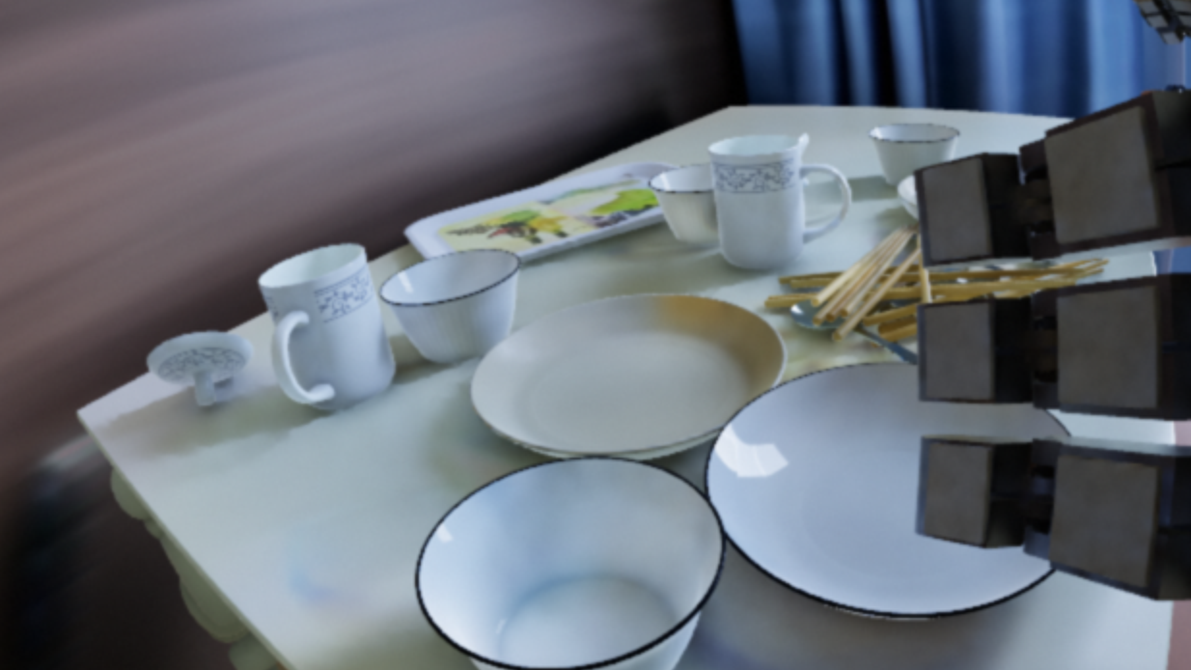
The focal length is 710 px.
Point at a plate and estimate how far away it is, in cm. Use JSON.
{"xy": [524, 385], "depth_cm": 46.9}
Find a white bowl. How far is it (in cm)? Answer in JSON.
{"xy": [601, 576], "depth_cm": 29.8}
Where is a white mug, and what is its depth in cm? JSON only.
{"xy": [775, 195], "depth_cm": 54.5}
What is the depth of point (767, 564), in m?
0.262
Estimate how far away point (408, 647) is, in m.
0.289
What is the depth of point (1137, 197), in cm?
10.7
